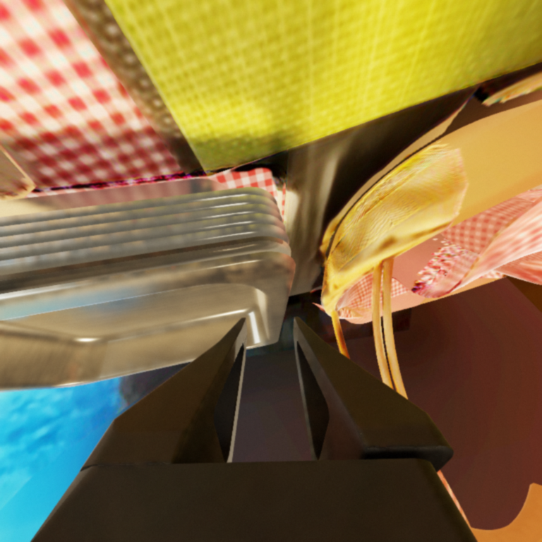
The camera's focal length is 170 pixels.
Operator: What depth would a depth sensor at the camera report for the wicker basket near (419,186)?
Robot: It's 120 millimetres away.
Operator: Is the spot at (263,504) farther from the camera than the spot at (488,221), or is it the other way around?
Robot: I'd go with the spot at (488,221).
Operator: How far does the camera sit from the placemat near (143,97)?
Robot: Somewhere near 95 millimetres.
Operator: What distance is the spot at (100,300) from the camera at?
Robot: Looks like 75 millimetres.
